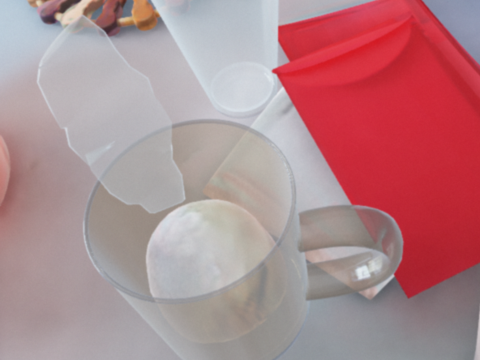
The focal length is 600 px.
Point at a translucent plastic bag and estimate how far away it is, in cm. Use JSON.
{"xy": [117, 145], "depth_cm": 22.0}
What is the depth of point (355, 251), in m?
0.294
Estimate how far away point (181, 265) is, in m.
0.220
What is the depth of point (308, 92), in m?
0.332
